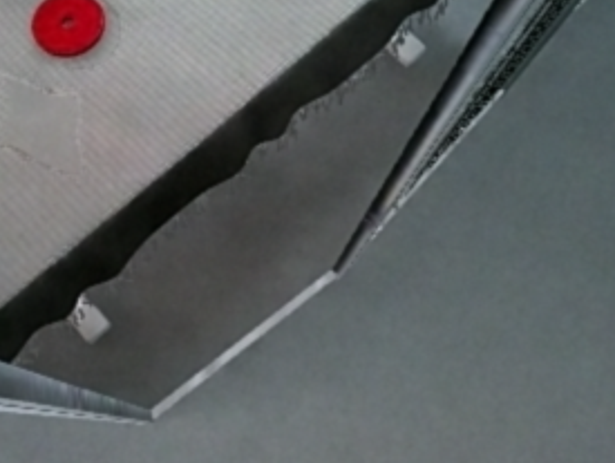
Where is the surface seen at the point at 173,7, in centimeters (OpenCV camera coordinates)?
(-17.9, -29.8, 98.3)

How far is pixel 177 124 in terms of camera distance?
94.3 centimetres

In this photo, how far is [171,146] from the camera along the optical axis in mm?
935

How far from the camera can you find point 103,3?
0.98 m

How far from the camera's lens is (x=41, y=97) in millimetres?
936

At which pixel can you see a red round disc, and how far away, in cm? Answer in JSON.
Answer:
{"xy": [65, 39], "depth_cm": 94.7}

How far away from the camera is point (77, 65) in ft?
3.12

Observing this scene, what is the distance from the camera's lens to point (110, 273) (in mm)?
1036

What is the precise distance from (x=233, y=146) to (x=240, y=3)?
190mm

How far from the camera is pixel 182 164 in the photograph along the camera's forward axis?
939 millimetres

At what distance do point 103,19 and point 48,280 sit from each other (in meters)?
0.35

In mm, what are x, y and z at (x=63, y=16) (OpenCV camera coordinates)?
(-321, -283, 955)

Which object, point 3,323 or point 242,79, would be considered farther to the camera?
point 242,79

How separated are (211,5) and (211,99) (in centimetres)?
13.6

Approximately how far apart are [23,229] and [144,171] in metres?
0.16

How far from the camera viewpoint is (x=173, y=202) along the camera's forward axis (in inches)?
40.65
